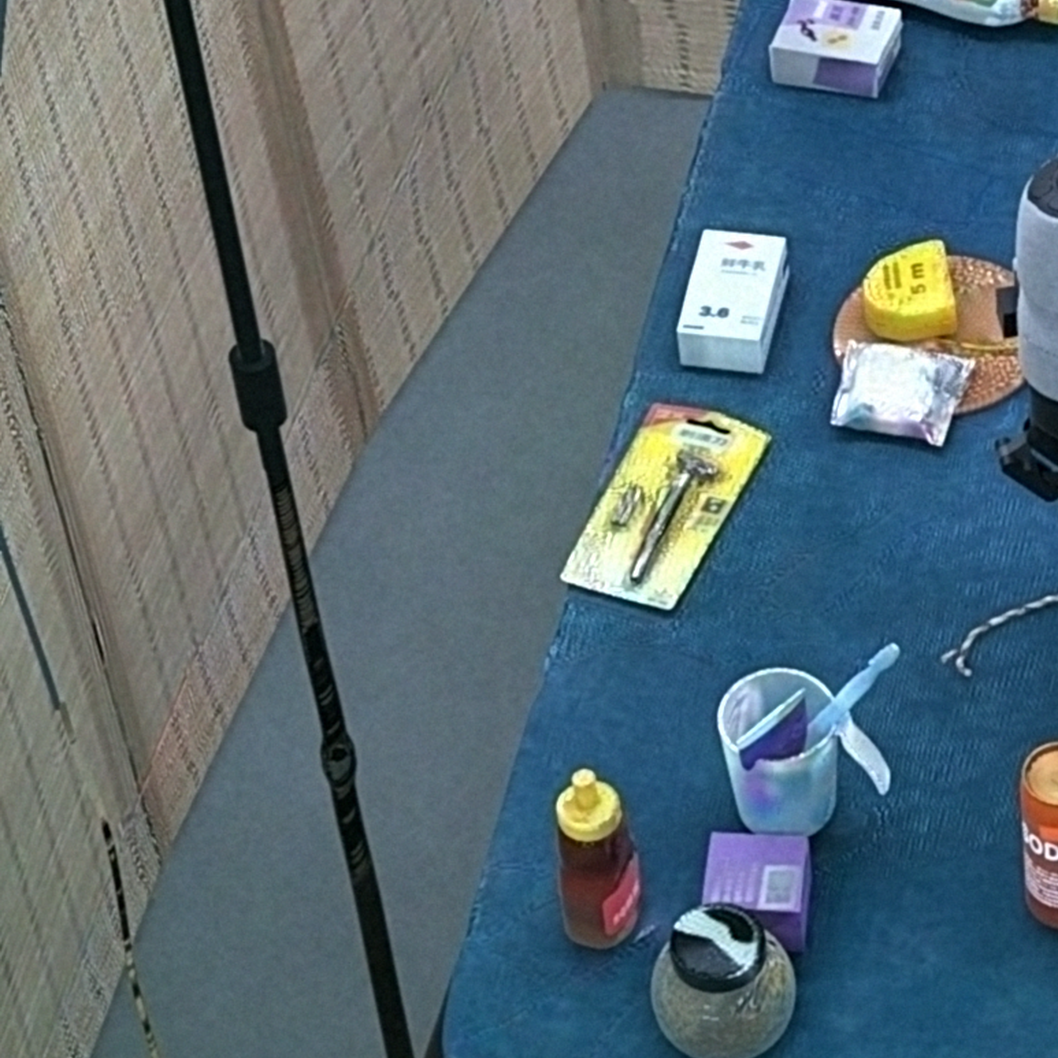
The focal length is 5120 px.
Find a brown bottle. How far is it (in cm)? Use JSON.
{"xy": [591, 905], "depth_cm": 347.6}
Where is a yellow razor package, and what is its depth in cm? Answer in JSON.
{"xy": [622, 534], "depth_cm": 376.3}
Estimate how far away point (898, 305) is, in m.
3.85
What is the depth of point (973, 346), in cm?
385.3
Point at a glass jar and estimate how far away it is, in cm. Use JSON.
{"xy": [691, 1023], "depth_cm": 341.0}
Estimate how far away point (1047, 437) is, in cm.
353.3
